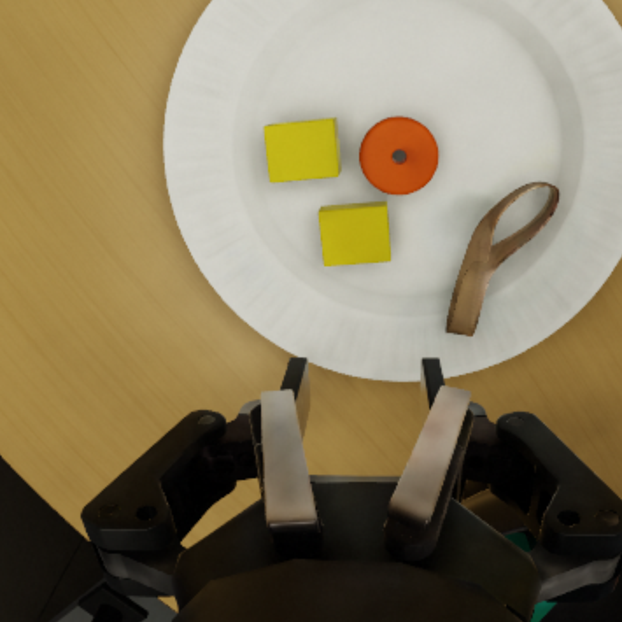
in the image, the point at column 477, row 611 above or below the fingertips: Below.
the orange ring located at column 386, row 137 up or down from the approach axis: Up.
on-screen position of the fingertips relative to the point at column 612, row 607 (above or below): Above.
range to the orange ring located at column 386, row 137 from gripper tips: 106 mm.
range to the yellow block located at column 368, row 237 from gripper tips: 72 mm.
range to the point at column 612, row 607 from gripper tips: 266 mm.
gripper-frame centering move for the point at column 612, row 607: 164 mm to the right / 206 mm down.
